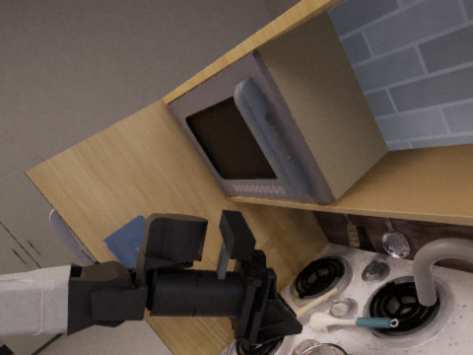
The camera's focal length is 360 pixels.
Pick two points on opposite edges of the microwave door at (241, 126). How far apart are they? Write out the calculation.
True size ≈ 19.0 cm
Edge pixels: (212, 78), (285, 198)
Size in the image = √((285 − 212)² + (198 − 78)²) = 140 px
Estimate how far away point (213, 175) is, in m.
0.676
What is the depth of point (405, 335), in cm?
50.7
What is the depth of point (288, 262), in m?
0.777
